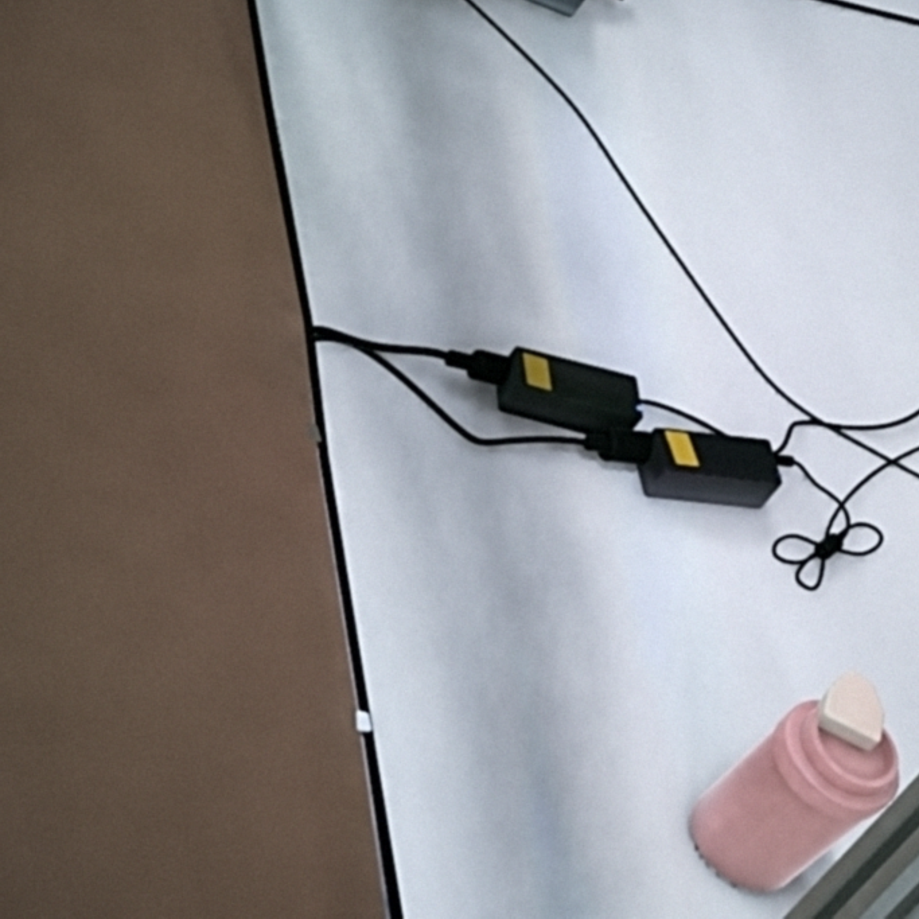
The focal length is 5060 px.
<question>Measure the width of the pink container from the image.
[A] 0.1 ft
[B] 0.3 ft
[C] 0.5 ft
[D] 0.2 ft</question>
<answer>B</answer>
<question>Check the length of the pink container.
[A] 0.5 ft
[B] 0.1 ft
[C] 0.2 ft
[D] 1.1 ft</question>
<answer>A</answer>
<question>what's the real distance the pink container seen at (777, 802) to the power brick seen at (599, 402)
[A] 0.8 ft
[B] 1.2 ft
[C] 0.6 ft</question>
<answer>B</answer>
